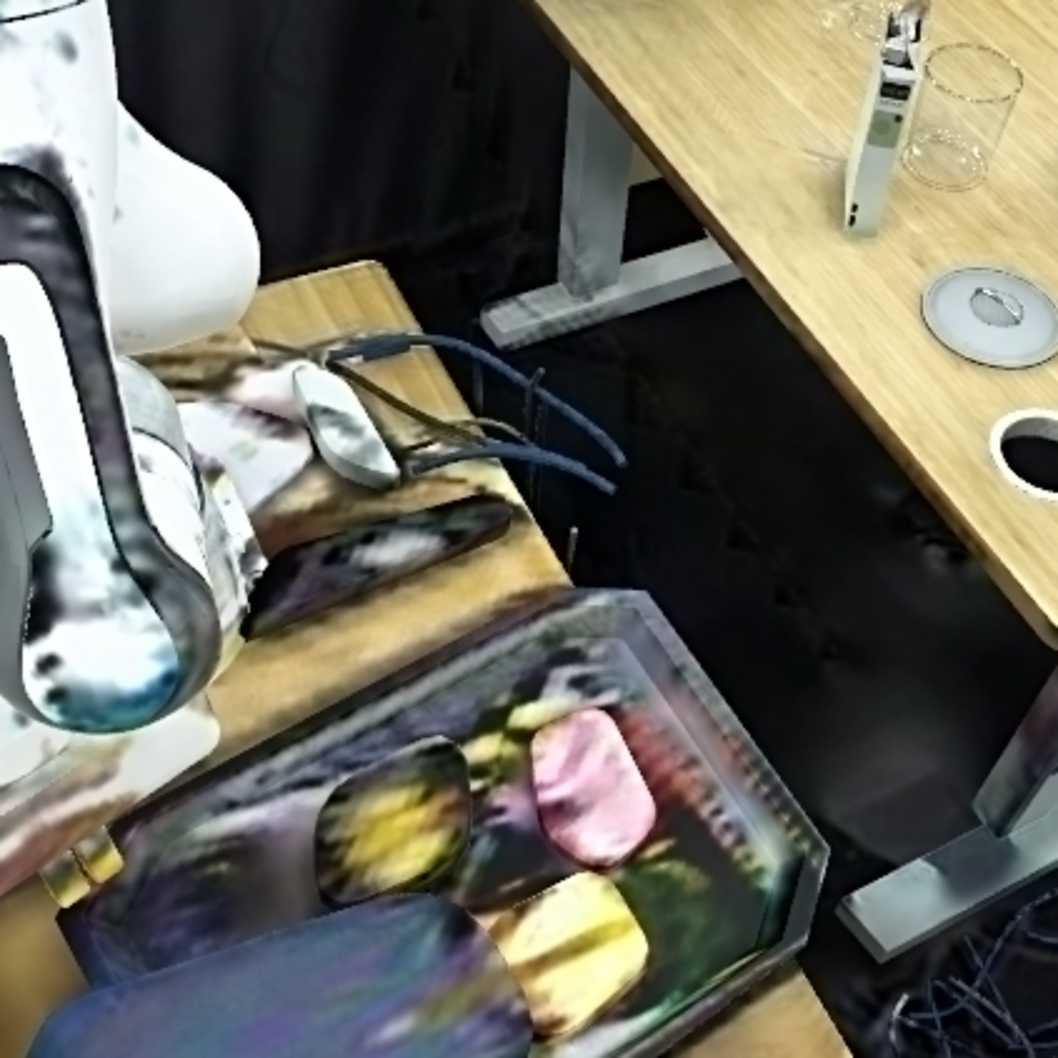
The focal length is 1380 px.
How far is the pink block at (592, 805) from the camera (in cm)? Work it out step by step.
Real size ≈ 10.8 cm
Endpoints: (551, 723), (622, 865)
Size in pixels = sqrt((622 - 551)^2 + (865 - 723)^2) = 159 px
Distance from the camera = focal length * real size / size in pixels = 1380 * 10.8 / 159 = 93.7 cm
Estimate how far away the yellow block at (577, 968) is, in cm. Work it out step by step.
Real size ≈ 8.0 cm
Endpoints: (540, 893), (601, 1015)
Size in pixels = sqrt((601 - 540)^2 + (1015 - 893)^2) = 136 px
Distance from the camera = focal length * real size / size in pixels = 1380 * 8.0 / 136 = 81.2 cm
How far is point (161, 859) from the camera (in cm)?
87.5
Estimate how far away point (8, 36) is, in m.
0.484
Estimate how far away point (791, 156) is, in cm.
127.7
